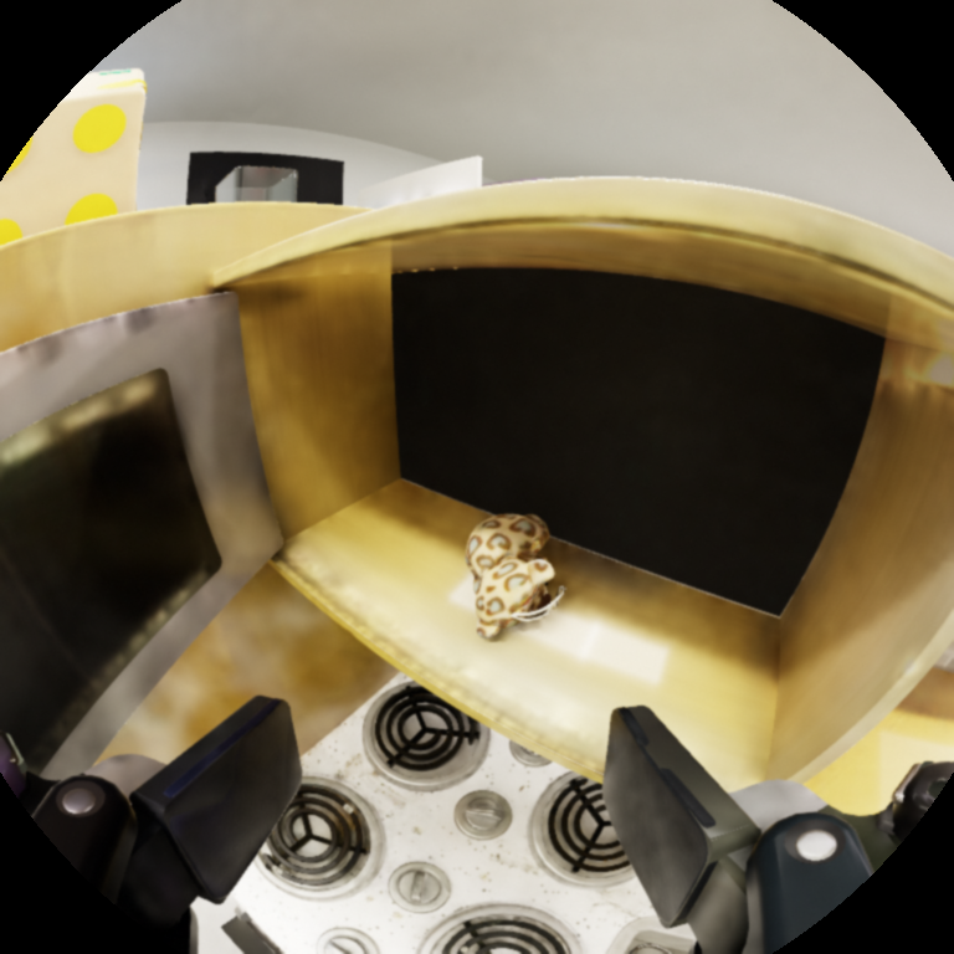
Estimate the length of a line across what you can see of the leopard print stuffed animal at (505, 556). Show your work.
True size ≈ 5.5 cm
Edge pixels: (493, 516), (524, 620)
Apparent size = sqrt((524 - 493)^2 + (620 - 516)^2) = 109 px
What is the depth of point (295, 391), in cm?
21.9
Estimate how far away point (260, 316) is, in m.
0.18
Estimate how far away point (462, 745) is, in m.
0.33
